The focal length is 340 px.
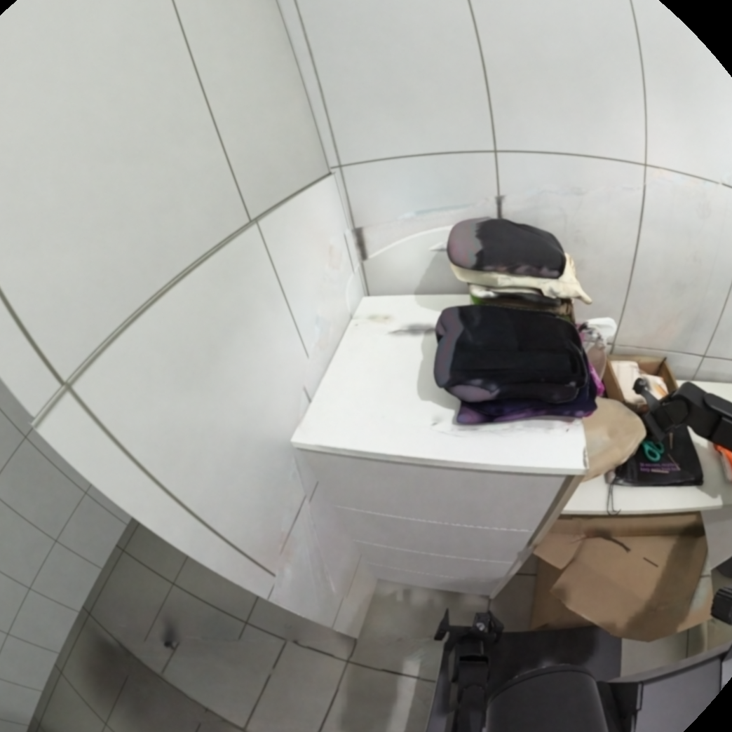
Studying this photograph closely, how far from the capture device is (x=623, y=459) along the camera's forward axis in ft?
1.695

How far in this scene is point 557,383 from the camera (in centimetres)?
44.4

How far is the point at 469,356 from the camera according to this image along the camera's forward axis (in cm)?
50.6

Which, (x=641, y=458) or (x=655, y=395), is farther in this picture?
(x=655, y=395)

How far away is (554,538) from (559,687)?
0.508 m

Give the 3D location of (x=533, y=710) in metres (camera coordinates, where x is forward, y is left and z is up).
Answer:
(0.160, -0.156, -0.292)

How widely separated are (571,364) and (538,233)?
259 mm

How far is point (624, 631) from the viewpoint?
408 millimetres

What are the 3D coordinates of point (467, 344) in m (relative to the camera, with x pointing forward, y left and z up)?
(0.524, -0.160, 0.034)

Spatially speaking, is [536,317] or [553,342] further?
[536,317]

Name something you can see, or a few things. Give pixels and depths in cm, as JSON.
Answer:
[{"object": "charcoal folded garment", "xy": [505, 247], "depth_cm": 53.5}, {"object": "cream garment", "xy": [564, 290], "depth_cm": 52.9}, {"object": "dark purple garment", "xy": [522, 404], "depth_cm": 45.9}, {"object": "black garment", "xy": [520, 357], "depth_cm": 48.4}]

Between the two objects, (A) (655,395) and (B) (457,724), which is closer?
(B) (457,724)

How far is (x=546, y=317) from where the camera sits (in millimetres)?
548

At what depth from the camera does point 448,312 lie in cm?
58.8

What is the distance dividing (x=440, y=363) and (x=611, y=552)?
61.3cm

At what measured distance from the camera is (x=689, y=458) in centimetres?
52.7

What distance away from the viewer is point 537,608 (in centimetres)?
90.9

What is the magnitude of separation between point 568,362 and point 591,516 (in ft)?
1.482
